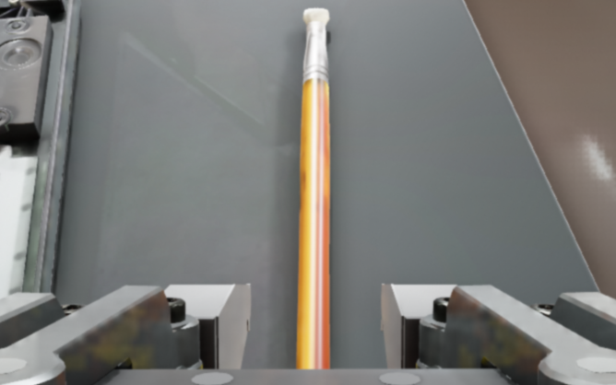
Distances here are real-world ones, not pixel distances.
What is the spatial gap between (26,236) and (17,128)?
0.041 meters

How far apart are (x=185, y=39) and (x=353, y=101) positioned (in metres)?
0.070

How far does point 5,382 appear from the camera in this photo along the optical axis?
6.1 centimetres

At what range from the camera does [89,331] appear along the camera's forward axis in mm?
77

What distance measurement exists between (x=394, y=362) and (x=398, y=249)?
0.087m

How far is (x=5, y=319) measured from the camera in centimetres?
8.4

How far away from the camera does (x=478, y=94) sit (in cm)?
26.1

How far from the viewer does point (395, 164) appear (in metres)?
0.240

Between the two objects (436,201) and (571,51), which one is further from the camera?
(571,51)

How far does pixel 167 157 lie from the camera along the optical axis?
24.3cm

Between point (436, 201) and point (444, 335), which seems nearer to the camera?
point (444, 335)

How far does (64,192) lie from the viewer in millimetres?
234

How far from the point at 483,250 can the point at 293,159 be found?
0.217 ft

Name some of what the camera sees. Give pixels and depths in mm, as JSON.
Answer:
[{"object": "orange handled brush", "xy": [313, 287], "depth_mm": 199}]

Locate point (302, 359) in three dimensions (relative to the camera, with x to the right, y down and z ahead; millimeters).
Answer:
(-1, 41, 187)

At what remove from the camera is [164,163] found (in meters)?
0.241

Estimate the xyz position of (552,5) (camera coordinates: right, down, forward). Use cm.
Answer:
(9.8, -7.5, 30.3)

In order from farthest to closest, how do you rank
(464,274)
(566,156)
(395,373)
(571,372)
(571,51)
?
(571,51) → (566,156) → (464,274) → (395,373) → (571,372)
